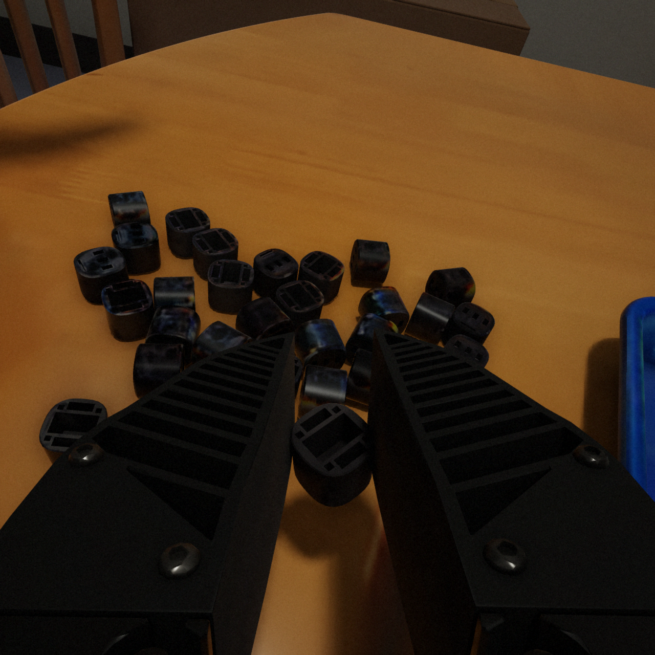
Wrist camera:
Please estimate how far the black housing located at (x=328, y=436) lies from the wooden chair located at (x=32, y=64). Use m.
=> 0.822m
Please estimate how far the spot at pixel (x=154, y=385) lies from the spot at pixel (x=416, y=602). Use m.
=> 0.100m
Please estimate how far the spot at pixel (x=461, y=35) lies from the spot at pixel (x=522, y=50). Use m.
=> 0.549m
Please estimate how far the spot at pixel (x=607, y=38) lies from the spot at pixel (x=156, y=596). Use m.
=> 2.002m
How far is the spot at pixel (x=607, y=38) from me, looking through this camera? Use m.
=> 1.564m
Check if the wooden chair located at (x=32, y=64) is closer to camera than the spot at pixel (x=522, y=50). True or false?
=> True
